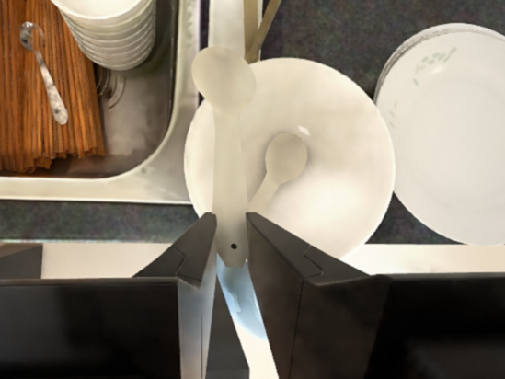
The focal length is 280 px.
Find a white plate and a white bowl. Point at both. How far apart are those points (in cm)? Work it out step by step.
White plate: at (491, 127), depth ≈ 27.6 cm
White bowl: at (140, 34), depth ≈ 34.0 cm
Offset in the image plane ≈ 38.0 cm
Depth offset = 34.0 − 27.6 = 6.4 cm
Straight-line distance = √(offset in the image plane² + depth offset²) = √(38.0² + 6.4²) = 38.5 cm
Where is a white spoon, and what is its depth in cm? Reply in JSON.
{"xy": [226, 72], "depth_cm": 16.6}
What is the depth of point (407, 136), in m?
0.265
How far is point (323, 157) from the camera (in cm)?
25.2
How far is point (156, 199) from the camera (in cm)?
29.1
